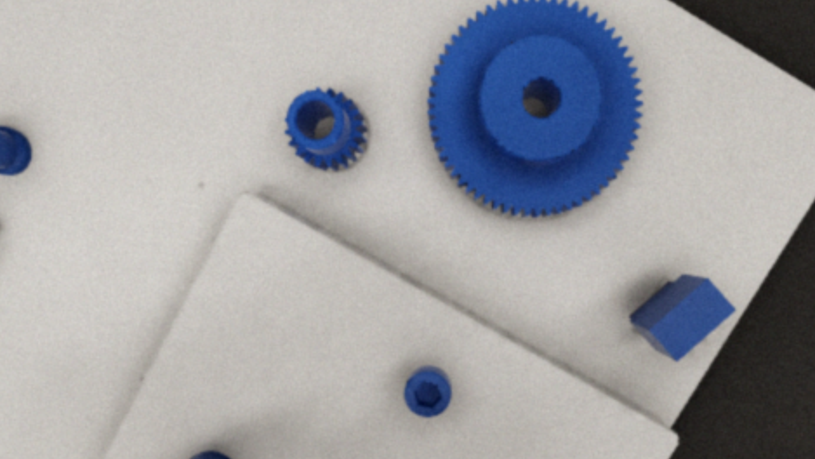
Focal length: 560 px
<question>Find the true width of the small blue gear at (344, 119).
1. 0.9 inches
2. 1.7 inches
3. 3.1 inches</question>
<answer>1</answer>
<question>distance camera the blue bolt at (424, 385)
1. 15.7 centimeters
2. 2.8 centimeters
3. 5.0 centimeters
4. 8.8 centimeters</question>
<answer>1</answer>
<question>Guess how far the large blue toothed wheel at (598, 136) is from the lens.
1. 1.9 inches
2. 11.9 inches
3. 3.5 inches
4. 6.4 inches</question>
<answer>4</answer>
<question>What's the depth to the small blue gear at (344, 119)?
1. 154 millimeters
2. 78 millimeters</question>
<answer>1</answer>
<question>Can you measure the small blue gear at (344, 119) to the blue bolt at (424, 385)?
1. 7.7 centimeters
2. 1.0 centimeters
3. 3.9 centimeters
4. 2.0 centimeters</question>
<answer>1</answer>
